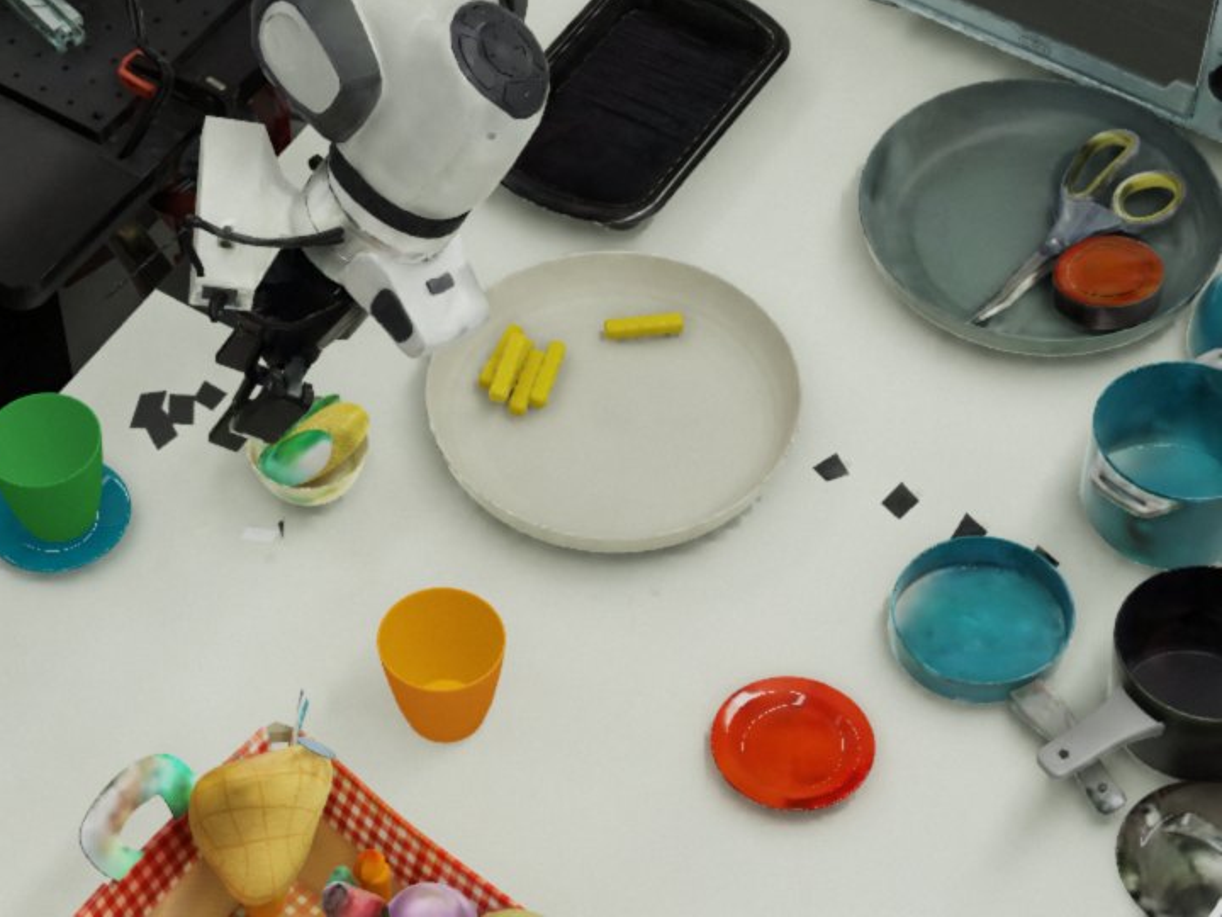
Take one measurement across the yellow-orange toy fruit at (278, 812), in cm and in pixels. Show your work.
Physical size ~ 8.7 cm
Edge pixels: (214, 868), (331, 766)
Size in the image = sqrt((331 - 214)**2 + (868 - 766)**2) = 155 px
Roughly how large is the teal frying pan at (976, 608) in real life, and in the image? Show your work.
Physical size ~ 11.6 cm
Edge pixels: (894, 585), (1065, 654)
Size in the image = sqrt((1065 - 894)**2 + (654 - 585)**2) = 184 px
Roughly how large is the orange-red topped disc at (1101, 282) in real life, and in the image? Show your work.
Physical size ~ 7.3 cm
Edge pixels: (1052, 282), (1163, 282)
Size in the image = 1163 - 1052 = 111 px
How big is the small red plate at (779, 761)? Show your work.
Physical size ~ 9.9 cm
Edge pixels: (711, 743), (875, 743)
Size in the image = 875 - 711 = 164 px
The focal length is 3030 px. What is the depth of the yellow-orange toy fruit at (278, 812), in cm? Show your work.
Distance = focal length * physical size / size in the image = 3030 * 8.7 / 155 = 170.1 cm
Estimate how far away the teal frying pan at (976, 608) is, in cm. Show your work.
Distance = focal length * physical size / size in the image = 3030 * 11.6 / 184 = 191.0 cm
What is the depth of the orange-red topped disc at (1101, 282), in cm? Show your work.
Distance = focal length * physical size / size in the image = 3030 * 7.3 / 111 = 199.3 cm
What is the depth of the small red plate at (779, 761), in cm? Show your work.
Distance = focal length * physical size / size in the image = 3030 * 9.9 / 164 = 182.9 cm
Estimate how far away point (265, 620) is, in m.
1.948
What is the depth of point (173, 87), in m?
2.170
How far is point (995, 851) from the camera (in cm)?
181.0
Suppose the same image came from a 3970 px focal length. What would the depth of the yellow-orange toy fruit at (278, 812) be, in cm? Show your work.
Distance = focal length * physical size / size in the image = 3970 * 8.7 / 155 = 222.8 cm
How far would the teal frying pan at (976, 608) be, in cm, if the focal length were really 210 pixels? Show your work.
Distance = focal length * physical size / size in the image = 210 * 11.6 / 184 = 13.2 cm
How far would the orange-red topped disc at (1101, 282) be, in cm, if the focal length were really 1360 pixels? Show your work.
Distance = focal length * physical size / size in the image = 1360 * 7.3 / 111 = 89.4 cm
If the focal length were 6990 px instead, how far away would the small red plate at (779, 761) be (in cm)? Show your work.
Distance = focal length * physical size / size in the image = 6990 * 9.9 / 164 = 422.0 cm
